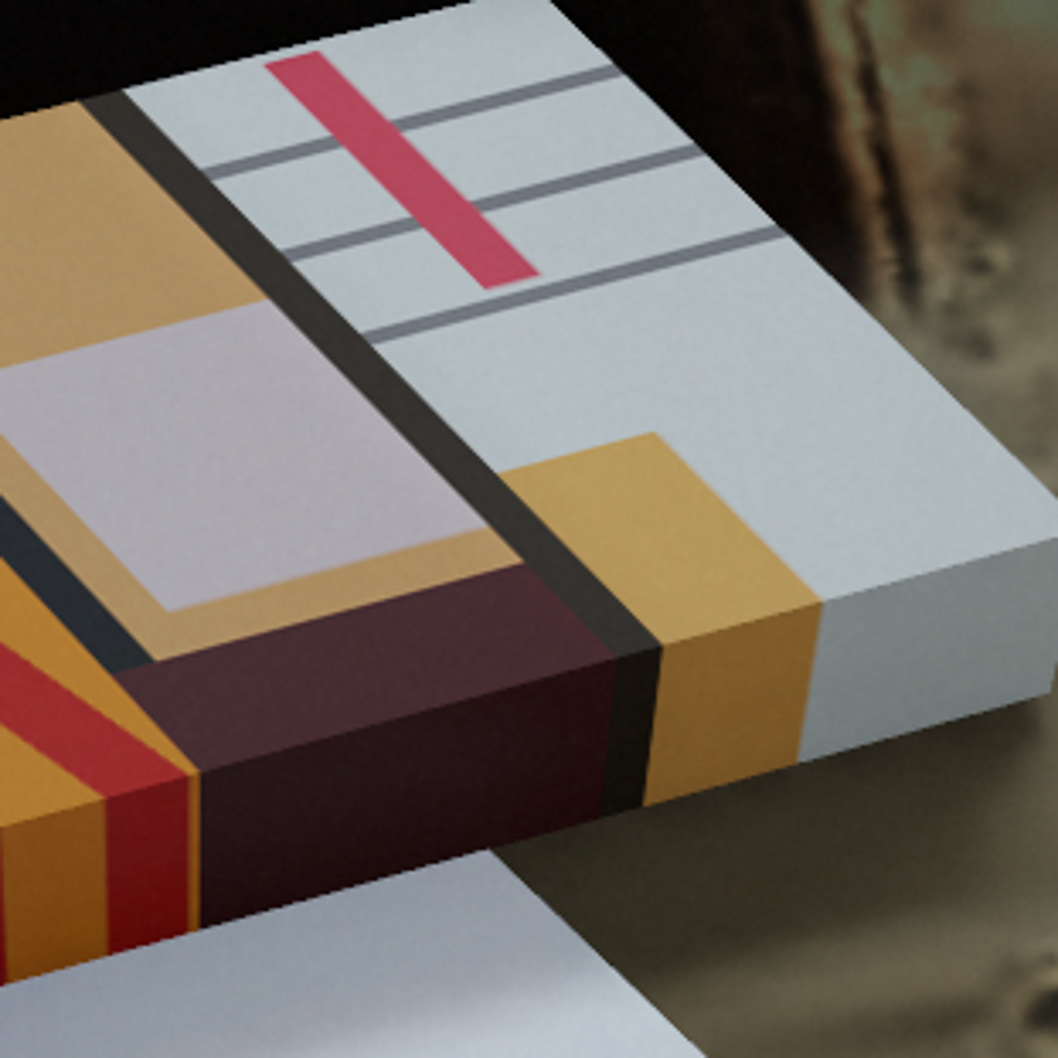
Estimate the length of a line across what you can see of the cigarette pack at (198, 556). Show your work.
True size ≈ 6.0 cm
Endpoints: (71, 102), (295, 902)
Apparent size = √((295 - 71)² + (902 - 102)²) = 831 px
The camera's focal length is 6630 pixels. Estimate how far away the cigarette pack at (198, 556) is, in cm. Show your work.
Distance from the camera = focal length · true size / apparent size = 6630 · 6.0 / 831 = 47.9 cm
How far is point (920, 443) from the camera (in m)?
0.47
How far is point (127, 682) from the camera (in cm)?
45.3
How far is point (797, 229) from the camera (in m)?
0.51
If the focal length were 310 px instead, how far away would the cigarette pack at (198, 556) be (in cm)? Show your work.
Distance from the camera = focal length · true size / apparent size = 310 · 6.0 / 831 = 2.2 cm
